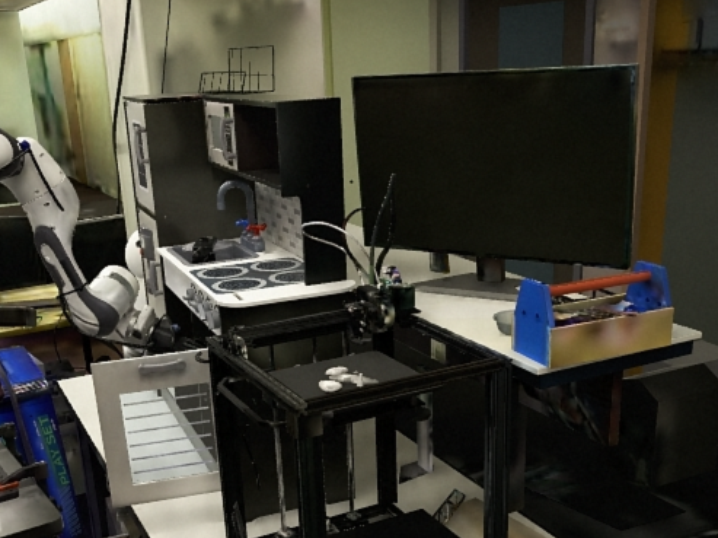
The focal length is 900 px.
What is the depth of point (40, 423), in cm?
261.4
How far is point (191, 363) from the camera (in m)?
1.894
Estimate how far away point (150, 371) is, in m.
1.849
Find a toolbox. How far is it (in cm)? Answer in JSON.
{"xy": [562, 337], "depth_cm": 146.0}
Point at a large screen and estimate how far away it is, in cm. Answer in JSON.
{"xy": [570, 130], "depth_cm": 172.2}
